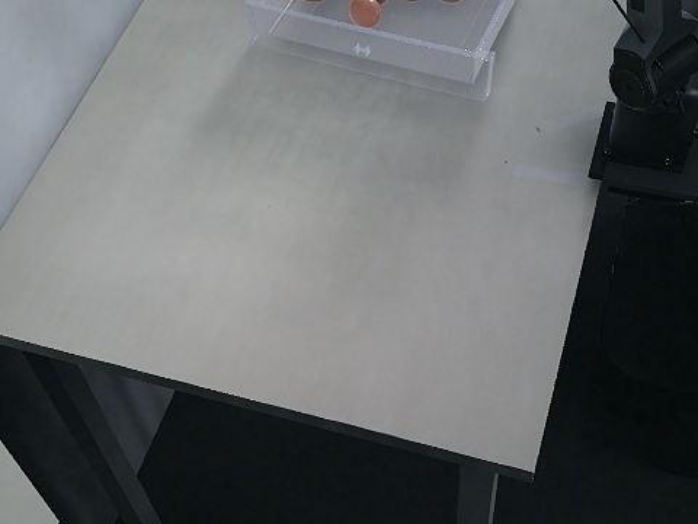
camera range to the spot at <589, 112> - 4.5 ft
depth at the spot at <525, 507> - 6.1 ft
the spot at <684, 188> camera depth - 4.1 ft
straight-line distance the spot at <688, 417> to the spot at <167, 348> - 3.2 ft
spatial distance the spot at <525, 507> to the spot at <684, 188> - 2.6 ft
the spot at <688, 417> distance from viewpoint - 5.8 ft
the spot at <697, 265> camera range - 6.2 ft
